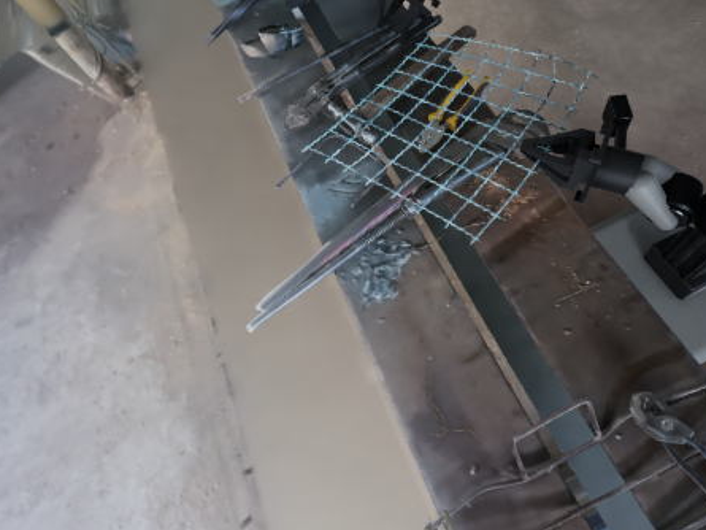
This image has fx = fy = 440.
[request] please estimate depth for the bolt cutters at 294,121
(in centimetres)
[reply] 85.5 cm
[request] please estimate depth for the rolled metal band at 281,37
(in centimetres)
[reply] 92.0 cm
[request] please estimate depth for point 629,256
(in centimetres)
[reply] 130.8 cm
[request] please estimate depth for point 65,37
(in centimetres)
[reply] 205.4 cm
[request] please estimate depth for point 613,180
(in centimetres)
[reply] 53.0 cm
